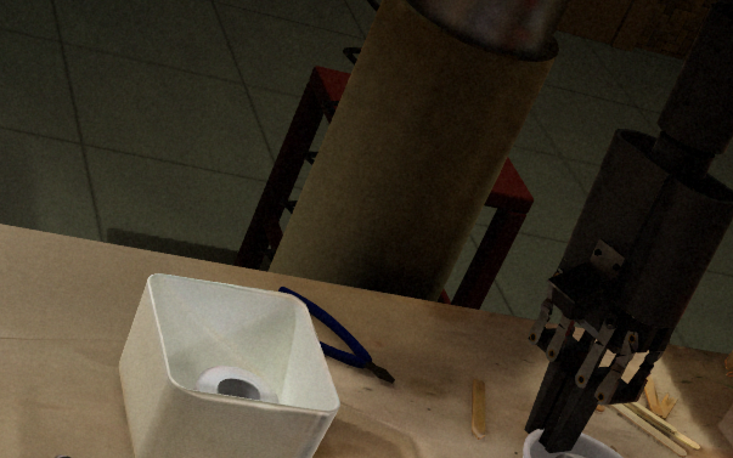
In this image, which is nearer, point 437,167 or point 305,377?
point 305,377

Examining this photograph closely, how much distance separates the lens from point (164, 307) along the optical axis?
1107 millimetres

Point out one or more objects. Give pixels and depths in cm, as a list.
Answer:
- blue handled cutting pliers [339,355]: 122.2 cm
- long stick [650,431]: 131.0 cm
- open white box [192,444]: 101.9 cm
- short stick [478,423]: 122.3 cm

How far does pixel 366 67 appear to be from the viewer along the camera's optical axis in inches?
53.28

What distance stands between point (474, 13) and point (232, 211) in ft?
5.446

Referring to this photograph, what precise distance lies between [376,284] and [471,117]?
181mm

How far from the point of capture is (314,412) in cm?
102.4

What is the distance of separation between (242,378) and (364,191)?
0.346m

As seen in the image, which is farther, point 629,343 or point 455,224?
point 455,224

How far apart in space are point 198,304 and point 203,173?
74.51 inches

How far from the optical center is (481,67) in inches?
51.11

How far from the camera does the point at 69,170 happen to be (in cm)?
281.2

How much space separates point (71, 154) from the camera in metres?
2.860

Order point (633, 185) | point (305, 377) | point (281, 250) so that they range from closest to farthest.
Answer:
point (633, 185)
point (305, 377)
point (281, 250)

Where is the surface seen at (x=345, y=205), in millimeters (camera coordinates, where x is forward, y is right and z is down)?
(1380, -18, -20)

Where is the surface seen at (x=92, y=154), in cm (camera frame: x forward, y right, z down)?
(289.0, -49.8, -13.5)

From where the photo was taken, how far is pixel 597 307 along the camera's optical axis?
101.2 cm

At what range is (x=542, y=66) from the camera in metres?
1.328
